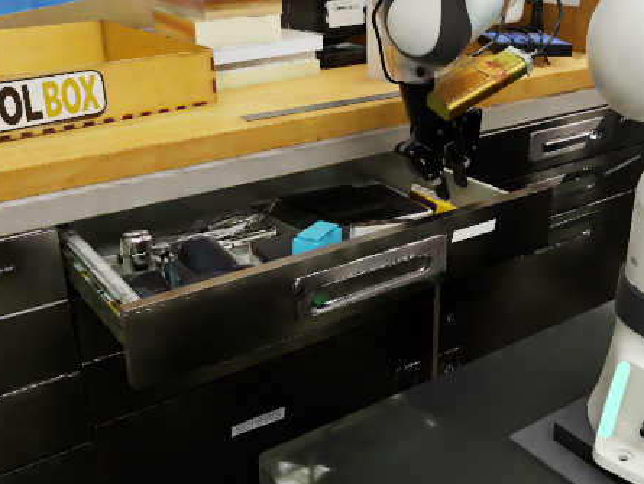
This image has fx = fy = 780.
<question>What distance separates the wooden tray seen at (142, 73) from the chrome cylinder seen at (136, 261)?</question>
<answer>250mm.</answer>
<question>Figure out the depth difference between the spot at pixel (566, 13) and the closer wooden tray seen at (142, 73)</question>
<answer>390mm.</answer>
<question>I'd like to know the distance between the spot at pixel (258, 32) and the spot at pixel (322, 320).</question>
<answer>540mm.</answer>
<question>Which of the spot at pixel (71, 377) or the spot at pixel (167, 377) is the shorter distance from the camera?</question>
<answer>The spot at pixel (167, 377).</answer>
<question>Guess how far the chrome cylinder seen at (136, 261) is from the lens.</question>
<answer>933mm.</answer>
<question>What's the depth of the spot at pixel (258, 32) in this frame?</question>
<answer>1190mm.</answer>
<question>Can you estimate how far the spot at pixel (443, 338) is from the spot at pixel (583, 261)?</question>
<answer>351mm.</answer>
